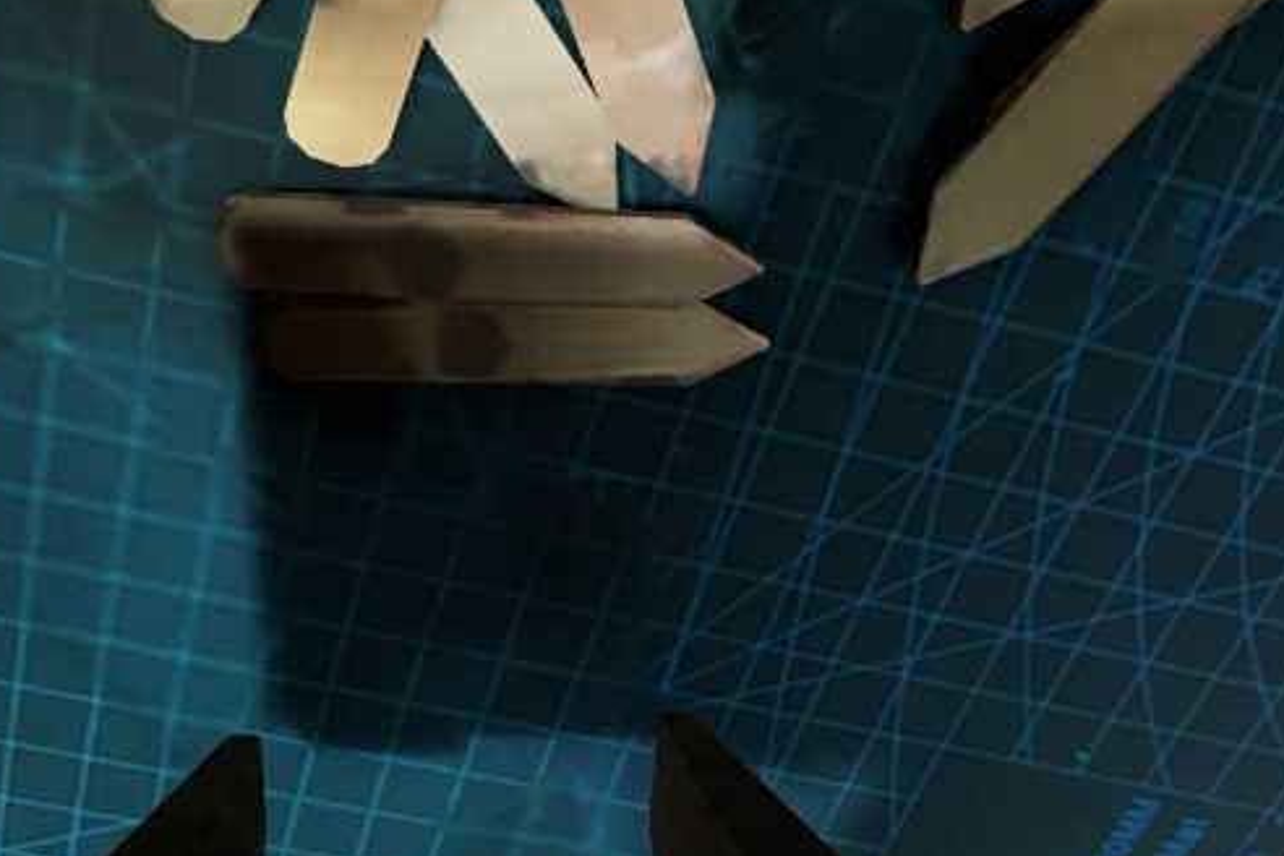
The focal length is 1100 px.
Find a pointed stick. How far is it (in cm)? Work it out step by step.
Location: (439, 327)
Endpoints: (256, 334), (766, 347)
Size in pixels = sqrt((766 - 256)**2 + (347 - 334)**2) = 510 px
True size ~ 5.8 cm
Depth = focal length * true size / size in pixels = 1100 * 5.8 / 510 = 12.5 cm
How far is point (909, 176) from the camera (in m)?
0.119
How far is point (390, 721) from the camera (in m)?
0.149
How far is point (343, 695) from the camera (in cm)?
14.7
